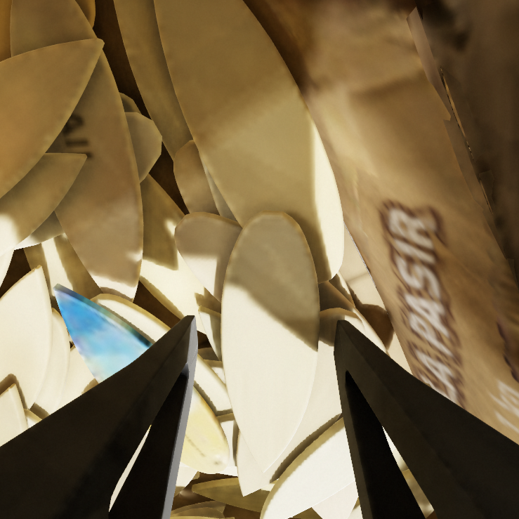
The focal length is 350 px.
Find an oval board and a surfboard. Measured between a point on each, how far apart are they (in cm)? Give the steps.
Oval board: pixel (312, 487), depth ~ 14.3 cm
Surfboard: pixel (255, 343), depth ~ 11.5 cm
Difference in the image plane ~ 7.4 cm
Depth difference = 14.3 - 11.5 = 2.8 cm
Straight-line distance = sqrt(difference in the image plane**2 + depth difference**2) = sqrt(7.4**2 + 2.8**2) = 7.9 cm
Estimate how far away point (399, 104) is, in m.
0.070
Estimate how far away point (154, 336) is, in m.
0.130
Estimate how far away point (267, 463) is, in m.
0.133
